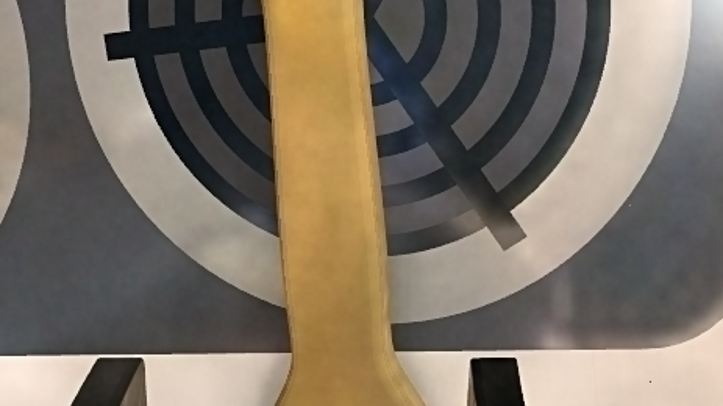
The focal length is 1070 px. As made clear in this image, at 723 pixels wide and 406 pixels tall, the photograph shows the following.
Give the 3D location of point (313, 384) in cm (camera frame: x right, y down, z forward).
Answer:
(-0.9, 3.4, 20.3)

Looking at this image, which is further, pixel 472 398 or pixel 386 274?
pixel 386 274

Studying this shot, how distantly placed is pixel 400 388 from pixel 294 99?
5.7cm

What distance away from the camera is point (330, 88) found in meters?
0.190

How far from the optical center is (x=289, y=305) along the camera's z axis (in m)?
0.201

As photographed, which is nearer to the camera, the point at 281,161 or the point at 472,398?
the point at 472,398

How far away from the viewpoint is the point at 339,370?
20.1cm

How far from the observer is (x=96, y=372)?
0.505ft

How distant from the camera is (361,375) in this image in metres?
0.200

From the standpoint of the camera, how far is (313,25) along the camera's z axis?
0.189 m

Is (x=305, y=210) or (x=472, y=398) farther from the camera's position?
(x=305, y=210)

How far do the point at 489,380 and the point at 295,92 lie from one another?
0.067 meters

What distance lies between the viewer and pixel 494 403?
0.480 feet

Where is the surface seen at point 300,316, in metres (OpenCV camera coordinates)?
(-0.011, 0.021, 0.200)

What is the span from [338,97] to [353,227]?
0.024 meters

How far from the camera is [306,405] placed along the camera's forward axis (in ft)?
0.668

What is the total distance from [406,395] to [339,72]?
0.061 m

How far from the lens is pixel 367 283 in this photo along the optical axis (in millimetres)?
196

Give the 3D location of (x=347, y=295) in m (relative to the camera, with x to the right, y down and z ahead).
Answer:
(-0.003, 0.017, 0.197)

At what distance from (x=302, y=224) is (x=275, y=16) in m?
0.038
